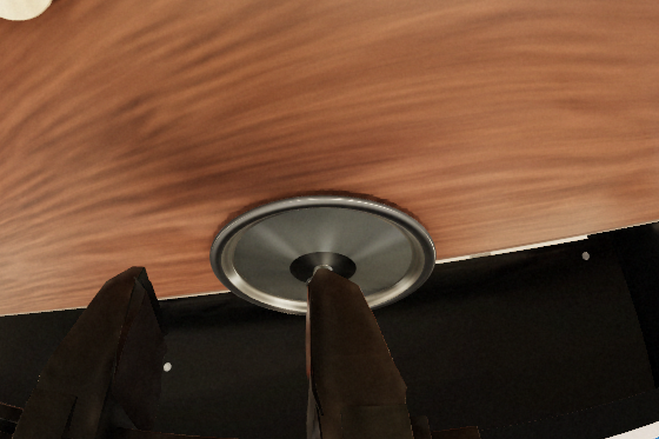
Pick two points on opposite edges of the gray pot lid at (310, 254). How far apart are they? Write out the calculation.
True size ~ 9.4 cm
Opposite edges: (209, 262), (435, 246)
Apparent size = sqrt((435 - 209)**2 + (262 - 246)**2) = 227 px
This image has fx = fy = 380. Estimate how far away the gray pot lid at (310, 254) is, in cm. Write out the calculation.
Depth = focal length * true size / apparent size = 380 * 9.4 / 227 = 15.7 cm
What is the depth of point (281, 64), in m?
0.088
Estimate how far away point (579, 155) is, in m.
0.103
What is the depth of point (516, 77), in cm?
8.3
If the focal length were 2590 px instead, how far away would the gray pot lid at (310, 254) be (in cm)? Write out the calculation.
Depth = focal length * true size / apparent size = 2590 * 9.4 / 227 = 107.3 cm
